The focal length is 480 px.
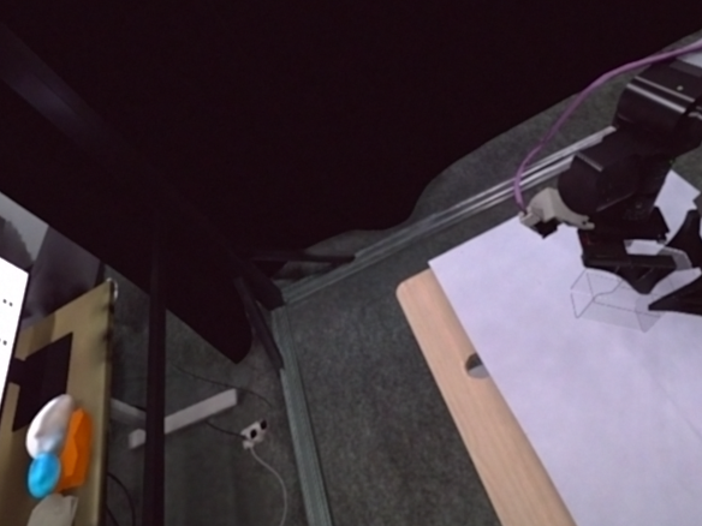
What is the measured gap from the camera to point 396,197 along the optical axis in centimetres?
183.2

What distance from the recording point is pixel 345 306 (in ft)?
6.148

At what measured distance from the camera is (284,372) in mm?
1798

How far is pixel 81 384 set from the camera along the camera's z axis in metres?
1.189

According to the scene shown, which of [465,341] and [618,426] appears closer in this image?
[618,426]

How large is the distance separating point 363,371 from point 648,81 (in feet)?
4.403

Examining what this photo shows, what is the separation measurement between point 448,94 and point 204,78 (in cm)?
85.1

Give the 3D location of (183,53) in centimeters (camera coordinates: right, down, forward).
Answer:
(-46.6, -57.9, 126.4)

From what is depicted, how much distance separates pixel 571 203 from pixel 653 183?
93 millimetres

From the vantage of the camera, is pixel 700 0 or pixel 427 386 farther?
pixel 700 0

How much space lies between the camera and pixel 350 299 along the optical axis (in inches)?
74.11

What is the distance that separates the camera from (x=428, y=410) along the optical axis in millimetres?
1561

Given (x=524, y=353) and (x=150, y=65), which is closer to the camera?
(x=524, y=353)

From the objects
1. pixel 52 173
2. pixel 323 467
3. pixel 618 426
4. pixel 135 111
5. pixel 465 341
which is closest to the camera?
pixel 618 426

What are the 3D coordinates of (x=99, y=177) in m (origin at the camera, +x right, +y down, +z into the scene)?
(-0.751, -0.255, 1.363)

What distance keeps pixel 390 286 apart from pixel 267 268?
524mm

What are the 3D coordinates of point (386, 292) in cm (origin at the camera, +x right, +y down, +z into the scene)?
(12.3, 10.6, 183.7)

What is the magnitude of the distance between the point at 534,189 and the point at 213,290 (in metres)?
1.239

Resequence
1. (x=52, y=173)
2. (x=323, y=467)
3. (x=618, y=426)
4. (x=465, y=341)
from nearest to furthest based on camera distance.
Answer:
(x=618, y=426) < (x=465, y=341) < (x=52, y=173) < (x=323, y=467)

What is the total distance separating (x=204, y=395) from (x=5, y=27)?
1410 mm

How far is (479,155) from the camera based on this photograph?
2.003 metres

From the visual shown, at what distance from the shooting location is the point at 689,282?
0.674 metres

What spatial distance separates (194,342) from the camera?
81.81 inches
